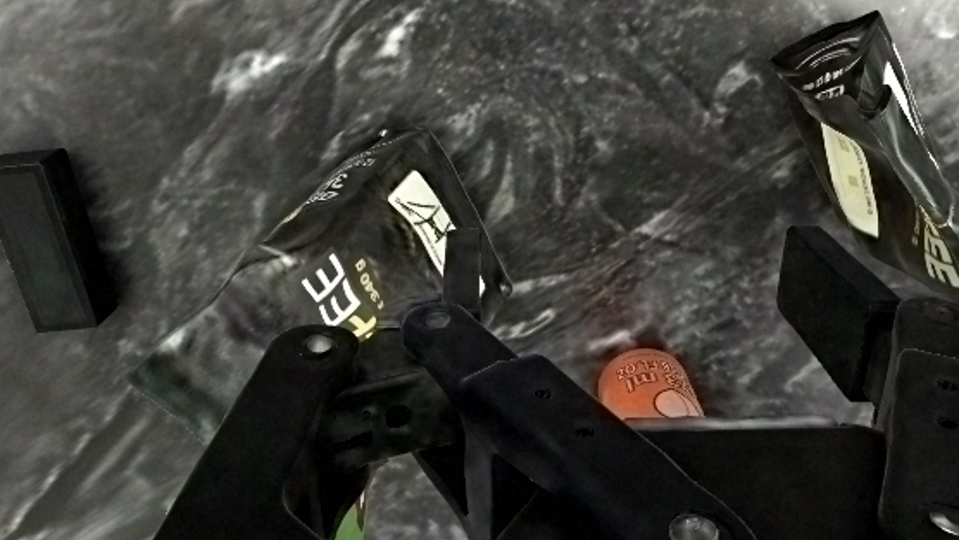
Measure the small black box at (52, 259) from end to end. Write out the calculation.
Actual span ≈ 12.3 cm
Edges: (17, 152), (76, 329)
Span in the image = √((76 - 17)² + (329 - 152)²) = 187 px
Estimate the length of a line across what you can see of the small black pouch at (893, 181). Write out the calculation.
Actual span ≈ 7.3 cm
Edges: (836, 215), (937, 157)
Span in the image = √((937 - 836)² + (215 - 157)²) = 116 px
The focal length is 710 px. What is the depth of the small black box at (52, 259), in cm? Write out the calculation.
Distance from the camera = focal length · actual span / span in the image = 710 · 12.3 / 187 = 46.7 cm
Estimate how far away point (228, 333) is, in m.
0.346
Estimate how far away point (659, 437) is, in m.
0.094
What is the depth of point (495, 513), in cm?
9.9
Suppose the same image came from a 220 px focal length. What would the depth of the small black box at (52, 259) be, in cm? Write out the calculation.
Distance from the camera = focal length · actual span / span in the image = 220 · 12.3 / 187 = 14.5 cm
